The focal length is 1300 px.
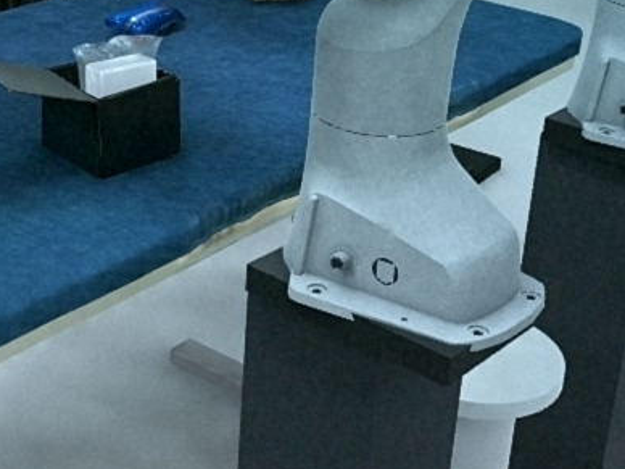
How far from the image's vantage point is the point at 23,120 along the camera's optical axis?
141.0 cm

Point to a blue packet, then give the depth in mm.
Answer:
[136,23], 1662 mm

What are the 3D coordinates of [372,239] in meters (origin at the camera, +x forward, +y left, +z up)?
(1.036, -0.047, -0.004)

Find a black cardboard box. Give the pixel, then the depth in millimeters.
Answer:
[131,134], 1285 millimeters

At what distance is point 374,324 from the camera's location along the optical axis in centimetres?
103.1

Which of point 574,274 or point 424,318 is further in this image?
point 574,274

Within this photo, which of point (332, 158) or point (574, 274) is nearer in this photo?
point (332, 158)

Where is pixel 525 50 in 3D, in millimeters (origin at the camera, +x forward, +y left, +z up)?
(1743, -282, 244)

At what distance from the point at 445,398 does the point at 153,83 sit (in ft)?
1.368

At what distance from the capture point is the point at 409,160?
103.0 cm

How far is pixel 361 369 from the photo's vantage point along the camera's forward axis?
107.6 cm

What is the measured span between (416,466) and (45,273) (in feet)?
1.213

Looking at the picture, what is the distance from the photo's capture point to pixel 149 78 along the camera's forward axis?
1306 mm

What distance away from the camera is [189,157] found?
1.351m

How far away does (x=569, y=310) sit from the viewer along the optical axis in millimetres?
1541

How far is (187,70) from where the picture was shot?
1589mm

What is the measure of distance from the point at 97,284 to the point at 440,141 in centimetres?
32.9

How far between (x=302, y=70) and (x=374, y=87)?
0.624 m

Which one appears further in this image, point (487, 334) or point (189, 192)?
point (189, 192)
